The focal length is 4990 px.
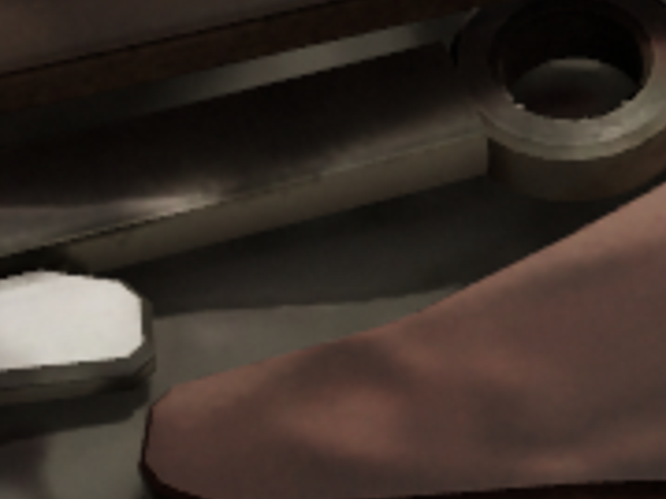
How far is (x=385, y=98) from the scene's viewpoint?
473 millimetres

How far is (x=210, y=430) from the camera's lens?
0.45m

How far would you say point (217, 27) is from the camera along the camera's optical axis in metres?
0.46

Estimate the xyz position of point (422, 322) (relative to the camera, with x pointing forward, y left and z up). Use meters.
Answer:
(0.456, -0.008, -0.007)

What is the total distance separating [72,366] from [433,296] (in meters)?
0.04

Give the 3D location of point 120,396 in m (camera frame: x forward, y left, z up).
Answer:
(0.460, 0.019, -0.013)

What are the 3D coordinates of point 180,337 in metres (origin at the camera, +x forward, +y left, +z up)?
(0.465, 0.014, -0.008)

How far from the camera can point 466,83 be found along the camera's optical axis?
47.6cm

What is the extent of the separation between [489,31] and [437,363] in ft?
0.14

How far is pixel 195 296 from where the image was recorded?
468mm

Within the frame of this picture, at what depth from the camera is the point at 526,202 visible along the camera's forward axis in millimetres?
481

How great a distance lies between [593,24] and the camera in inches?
19.05

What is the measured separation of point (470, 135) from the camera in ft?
1.54

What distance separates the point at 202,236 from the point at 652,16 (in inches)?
1.96

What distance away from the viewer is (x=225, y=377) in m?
0.46
